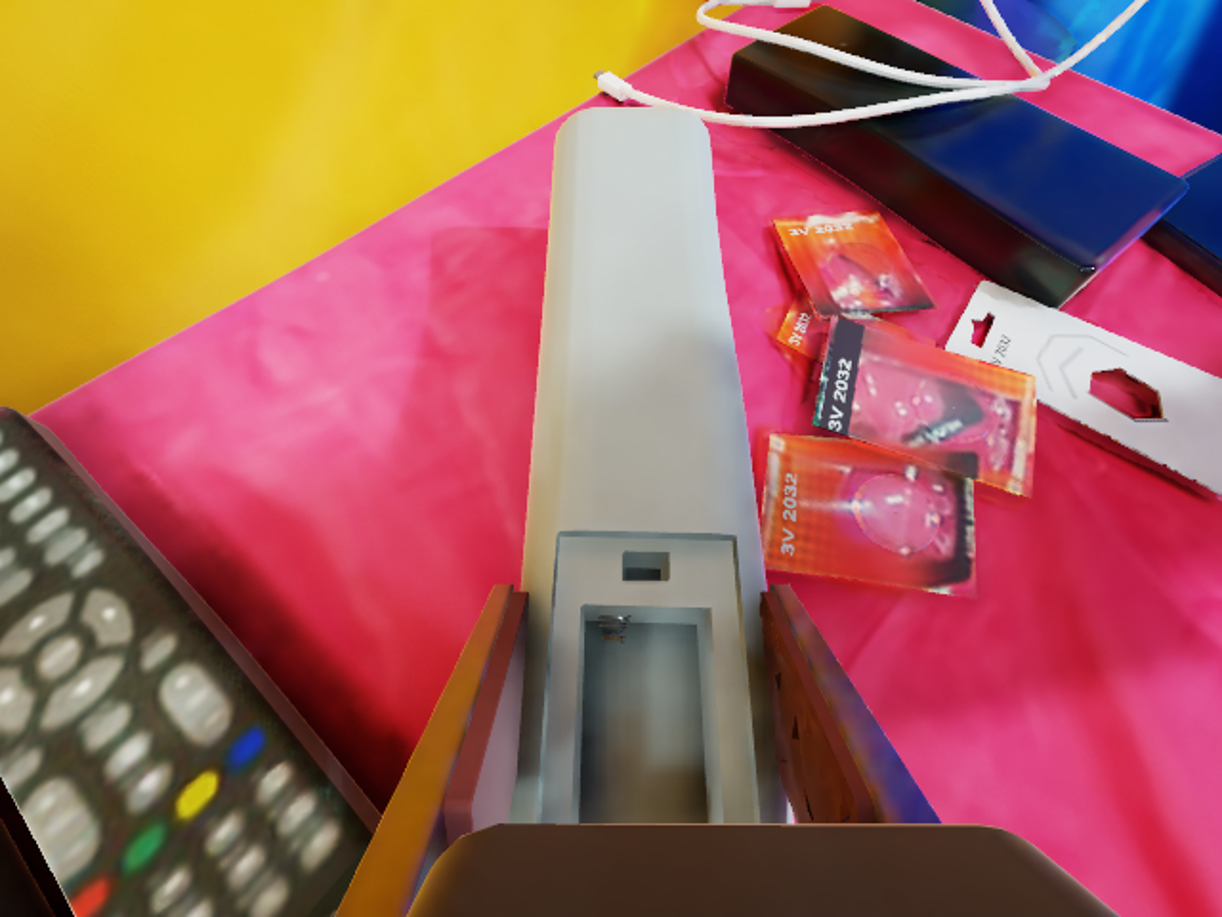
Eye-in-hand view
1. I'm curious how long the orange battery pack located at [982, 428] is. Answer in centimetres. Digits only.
6.6
